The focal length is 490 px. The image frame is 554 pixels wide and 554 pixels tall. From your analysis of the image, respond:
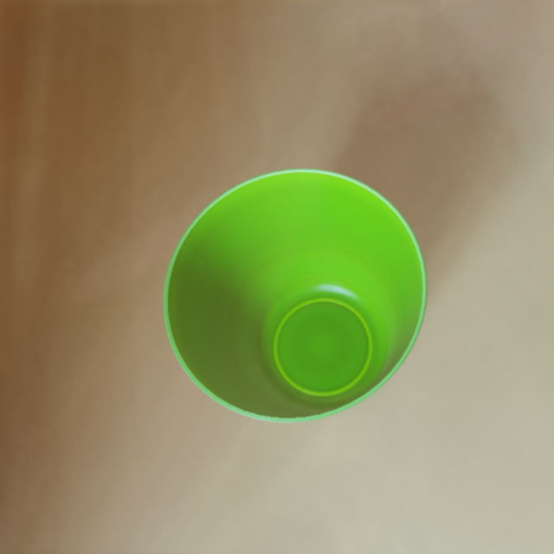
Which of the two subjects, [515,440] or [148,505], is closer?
[515,440]

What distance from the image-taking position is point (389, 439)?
0.660 feet

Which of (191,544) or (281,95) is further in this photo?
(281,95)

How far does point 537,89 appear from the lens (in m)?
0.243

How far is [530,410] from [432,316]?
5.3cm

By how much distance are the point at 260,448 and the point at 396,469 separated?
0.057m

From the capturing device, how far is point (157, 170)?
27.4 centimetres

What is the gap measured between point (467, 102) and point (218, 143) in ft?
0.434

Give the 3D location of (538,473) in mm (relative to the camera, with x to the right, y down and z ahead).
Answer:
(100, 75, 186)

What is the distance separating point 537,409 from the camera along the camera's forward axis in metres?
0.194

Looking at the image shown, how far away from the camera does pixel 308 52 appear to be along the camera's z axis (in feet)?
0.921

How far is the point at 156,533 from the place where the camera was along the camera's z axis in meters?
0.207

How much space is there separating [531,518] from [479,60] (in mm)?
216

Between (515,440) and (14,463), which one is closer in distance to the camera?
(515,440)

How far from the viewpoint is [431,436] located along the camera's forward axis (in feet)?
0.651

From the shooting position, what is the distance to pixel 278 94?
0.274 m

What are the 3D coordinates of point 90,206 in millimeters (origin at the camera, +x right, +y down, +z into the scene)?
(-105, -40, 274)
